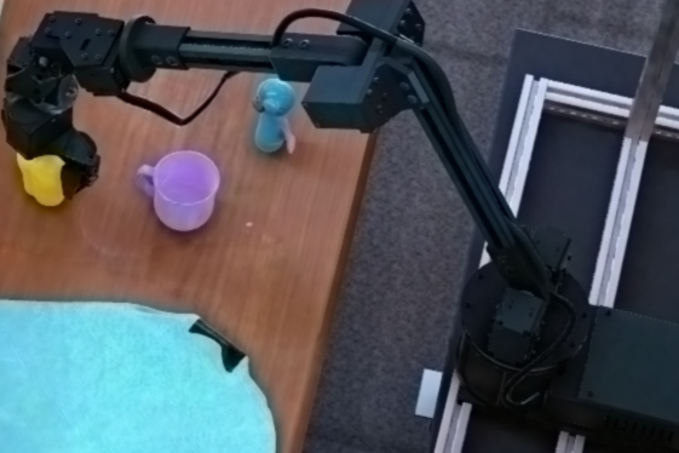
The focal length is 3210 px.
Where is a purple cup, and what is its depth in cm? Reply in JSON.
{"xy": [179, 200], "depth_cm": 255.3}
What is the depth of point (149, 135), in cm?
258.9
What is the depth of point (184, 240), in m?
2.54
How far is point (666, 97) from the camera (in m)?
2.67
